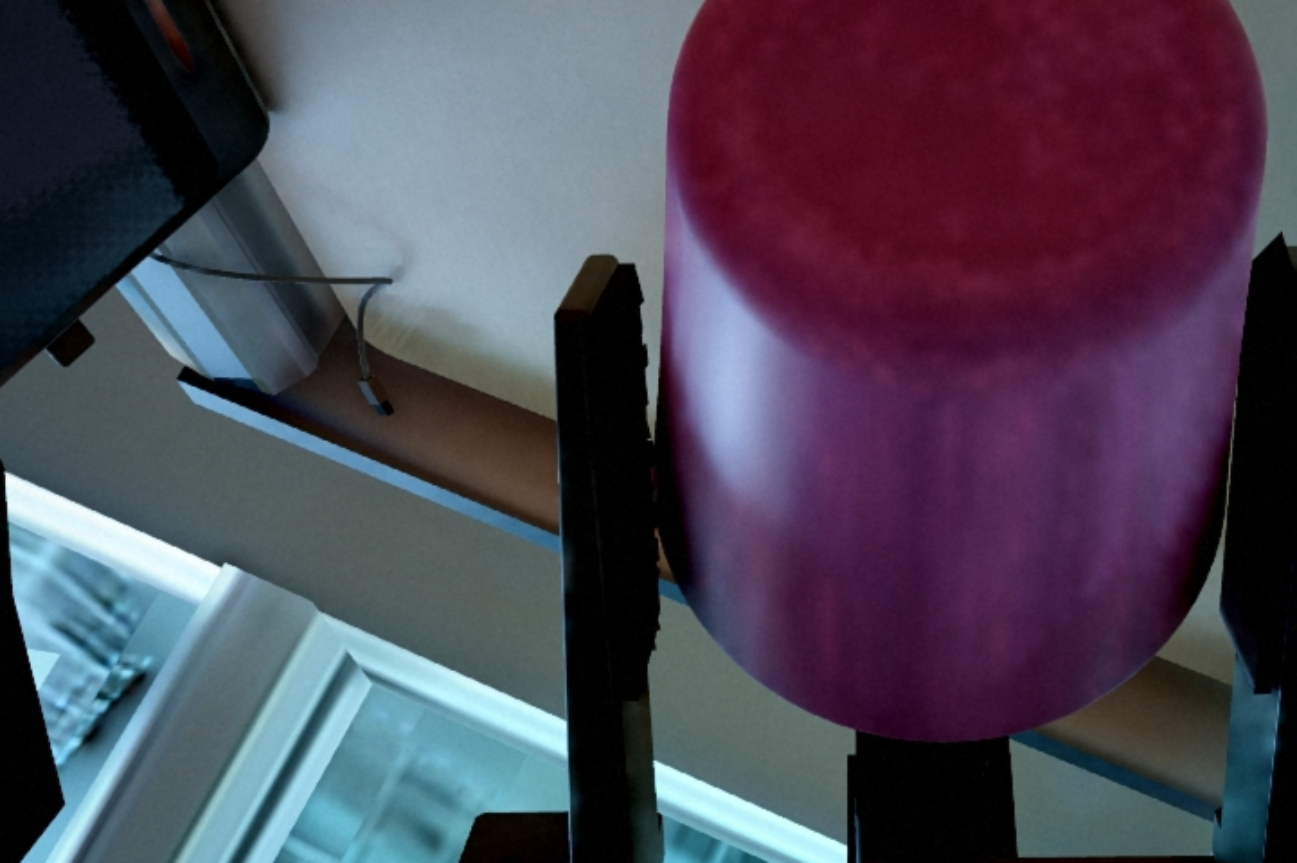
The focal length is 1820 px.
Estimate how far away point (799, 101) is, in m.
0.159
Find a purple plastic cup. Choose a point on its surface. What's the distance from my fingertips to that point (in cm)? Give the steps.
Where the fingertips would meet: at (885, 557), depth ~ 8.8 cm
Purple plastic cup: at (930, 527), depth ~ 17.9 cm
Forward = object depth - fingertip depth = 17.9 - 8.8 = 9.1 cm
Right of the fingertips ~ 0.7 cm
Down from the fingertips ~ -0.8 cm
Distance = sqrt(forward**2 + right**2 + down**2) = sqrt(9.1**2 + 0.7**2 + (-0.8)**2) = 9.2 cm
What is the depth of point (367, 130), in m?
0.792
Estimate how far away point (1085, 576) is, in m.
0.195
